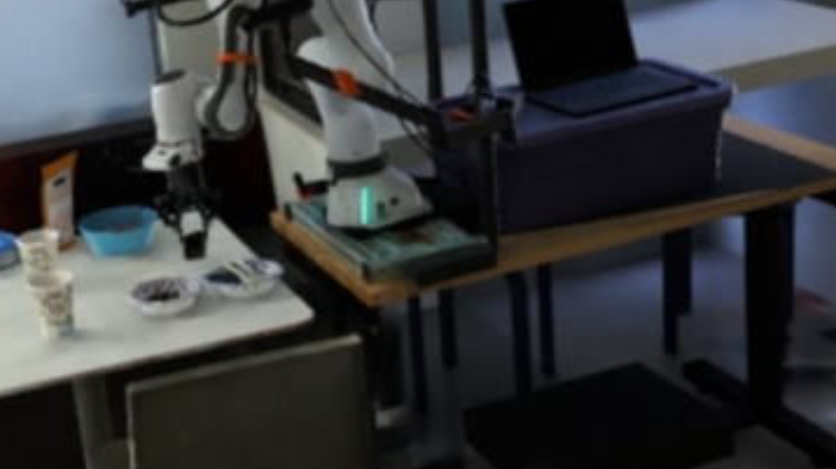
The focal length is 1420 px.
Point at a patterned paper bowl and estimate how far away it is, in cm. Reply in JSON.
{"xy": [148, 290], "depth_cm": 283.9}
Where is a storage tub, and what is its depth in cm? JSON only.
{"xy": [666, 157], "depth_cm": 302.1}
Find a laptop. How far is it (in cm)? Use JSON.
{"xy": [584, 45], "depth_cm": 320.1}
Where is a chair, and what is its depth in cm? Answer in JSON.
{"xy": [176, 458], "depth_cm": 240.1}
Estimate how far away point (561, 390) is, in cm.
357.0
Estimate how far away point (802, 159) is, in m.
3.17
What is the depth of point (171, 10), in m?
3.97
